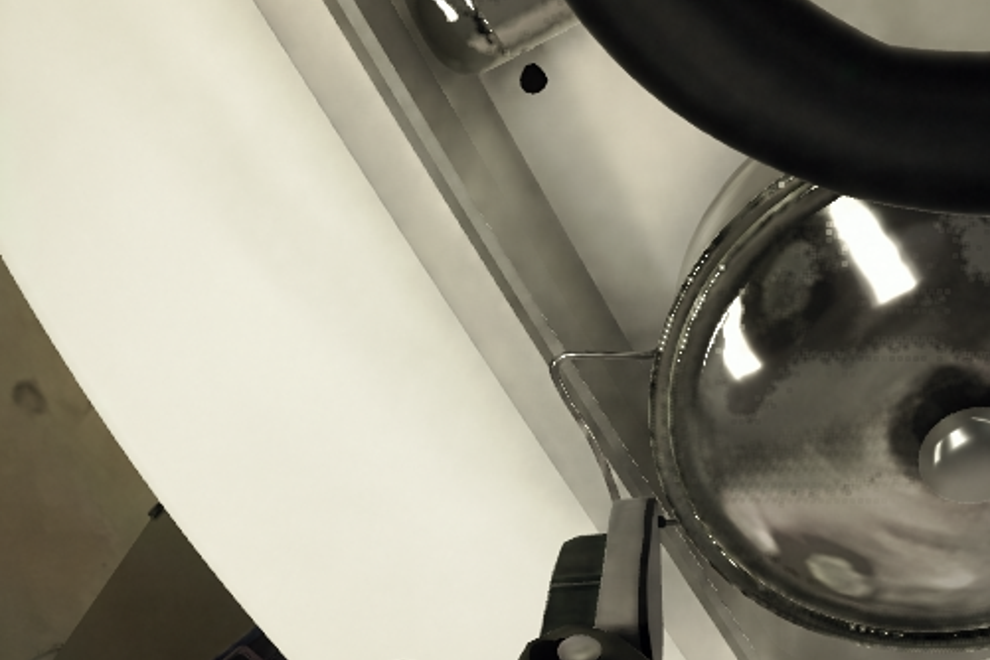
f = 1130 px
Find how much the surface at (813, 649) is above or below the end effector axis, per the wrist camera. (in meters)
0.058 m down
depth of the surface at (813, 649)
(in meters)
0.241 m
